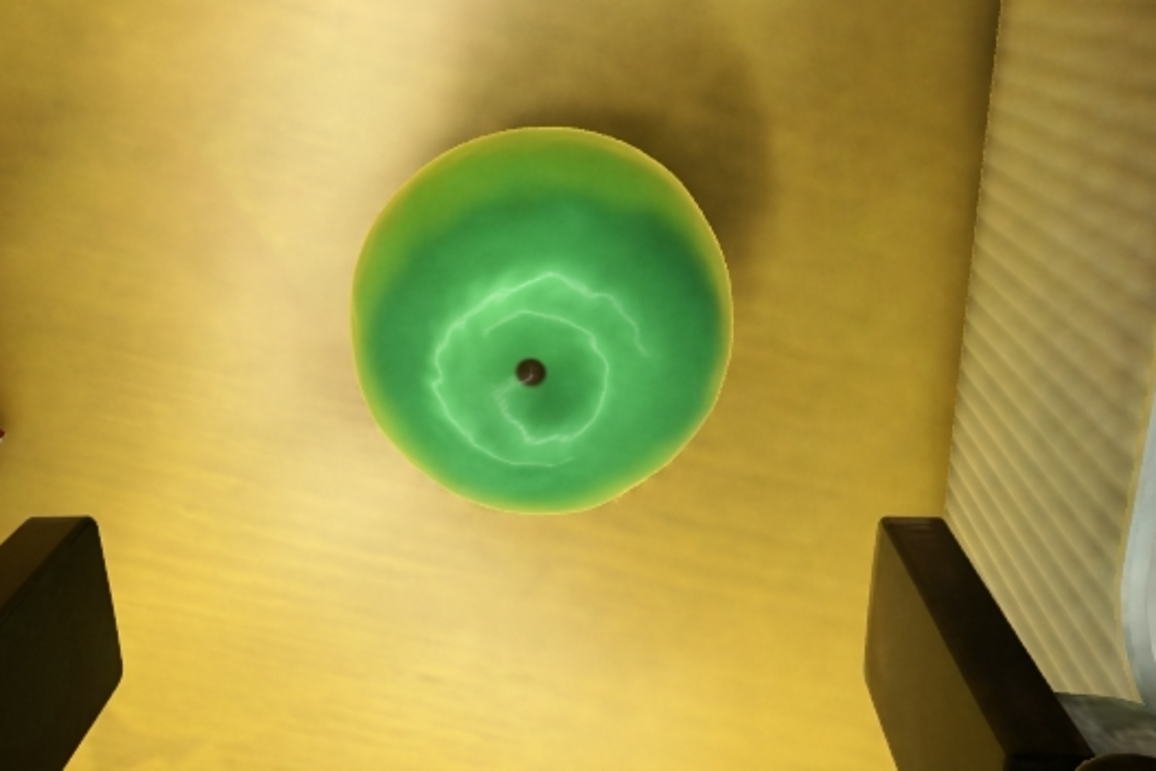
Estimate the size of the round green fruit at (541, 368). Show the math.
True span ~ 7.3 cm
Endpoints: (541, 127), (541, 514)
Span in the image = 514 - 127 = 387 px
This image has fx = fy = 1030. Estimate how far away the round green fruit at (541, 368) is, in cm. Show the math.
Distance from the camera = focal length * true span / span in the image = 1030 * 7.3 / 387 = 19.4 cm
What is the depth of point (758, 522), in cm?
26.9
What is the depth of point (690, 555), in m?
0.272
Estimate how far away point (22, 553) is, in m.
0.105
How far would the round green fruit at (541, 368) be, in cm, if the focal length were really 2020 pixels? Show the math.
Distance from the camera = focal length * true span / span in the image = 2020 * 7.3 / 387 = 38.1 cm
